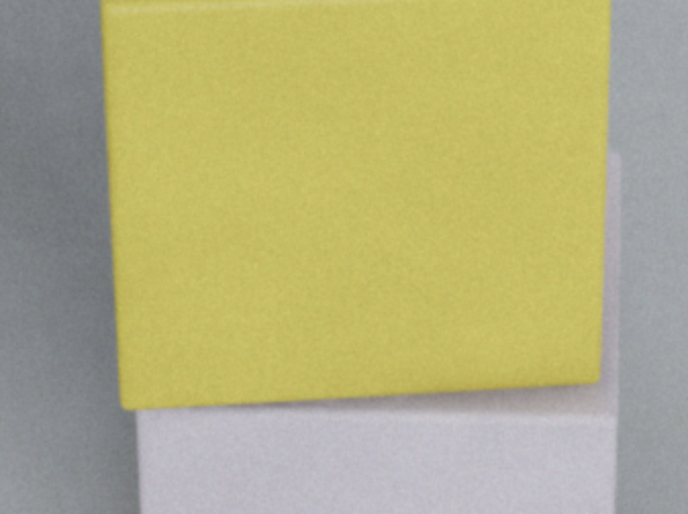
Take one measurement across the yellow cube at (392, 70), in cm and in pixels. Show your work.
Actual span ≈ 6.0 cm
Endpoints: (104, 84), (610, 60)
Span in pixels = sqrt((610 - 104)^2 + (84 - 60)^2) = 507 px
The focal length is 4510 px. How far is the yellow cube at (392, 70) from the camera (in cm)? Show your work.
Distance from the camera = focal length * actual span / span in pixels = 4510 * 6.0 / 507 = 53.4 cm
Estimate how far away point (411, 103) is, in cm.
53.9
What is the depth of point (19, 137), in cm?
71.4
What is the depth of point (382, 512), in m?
0.570
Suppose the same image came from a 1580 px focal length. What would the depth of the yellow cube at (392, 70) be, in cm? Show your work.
Distance from the camera = focal length * actual span / span in pixels = 1580 * 6.0 / 507 = 18.7 cm
